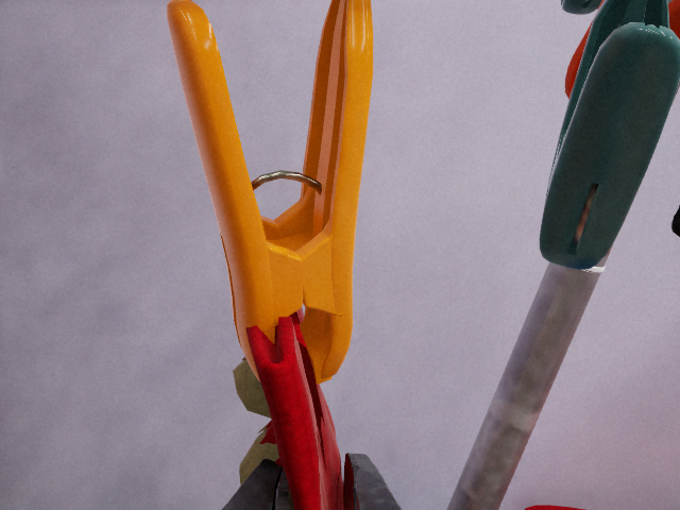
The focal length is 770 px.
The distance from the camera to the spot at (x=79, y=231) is 19.1 inches.
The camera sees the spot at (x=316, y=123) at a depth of 4.7 inches.
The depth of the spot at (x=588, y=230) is 6.2 inches.
